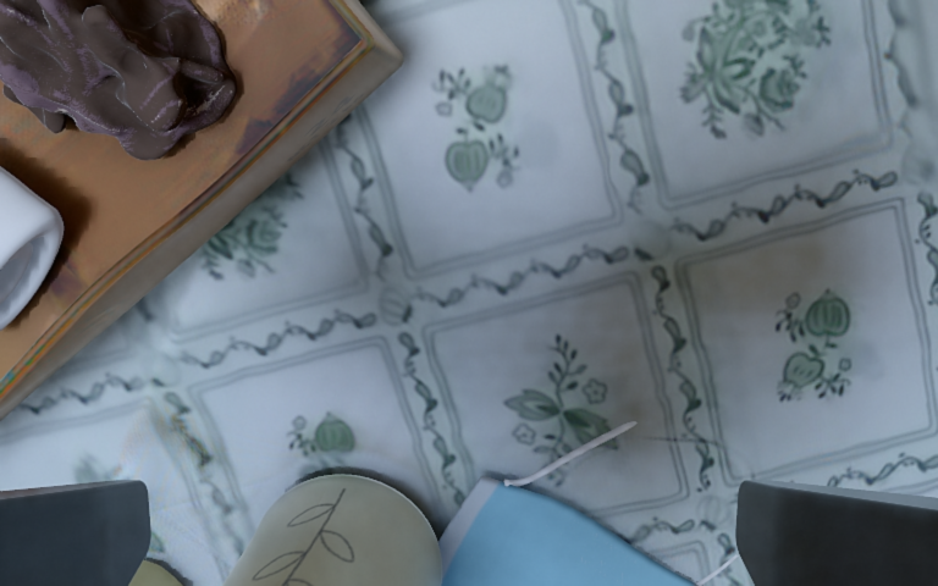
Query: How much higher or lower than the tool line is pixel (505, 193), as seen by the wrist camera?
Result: 3.8 cm up.
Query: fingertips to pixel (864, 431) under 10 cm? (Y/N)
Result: N.
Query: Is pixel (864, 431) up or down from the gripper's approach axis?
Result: Down.
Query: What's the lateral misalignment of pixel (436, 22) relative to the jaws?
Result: 0.6 cm left.
